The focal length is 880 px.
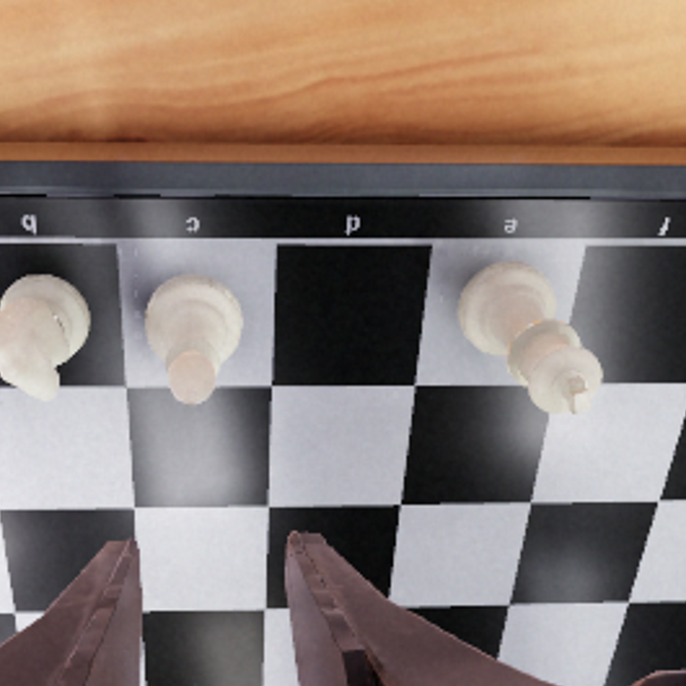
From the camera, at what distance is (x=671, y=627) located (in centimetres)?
23.6

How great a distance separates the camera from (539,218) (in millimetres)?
184

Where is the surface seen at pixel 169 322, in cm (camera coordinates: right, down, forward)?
(-3.5, -0.4, 17.2)

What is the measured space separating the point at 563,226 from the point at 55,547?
134 mm

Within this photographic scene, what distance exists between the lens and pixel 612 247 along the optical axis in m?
0.189

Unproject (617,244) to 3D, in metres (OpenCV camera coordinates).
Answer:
(0.055, -0.019, 0.189)

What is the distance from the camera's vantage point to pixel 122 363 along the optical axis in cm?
18.4

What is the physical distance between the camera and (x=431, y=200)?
0.180m

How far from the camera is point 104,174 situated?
169 millimetres

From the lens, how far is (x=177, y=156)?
175mm

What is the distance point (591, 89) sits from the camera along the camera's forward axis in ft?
0.640

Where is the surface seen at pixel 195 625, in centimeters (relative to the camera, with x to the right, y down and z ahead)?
(-3.8, 7.3, 21.5)

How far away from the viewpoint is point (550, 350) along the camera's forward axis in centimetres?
15.9
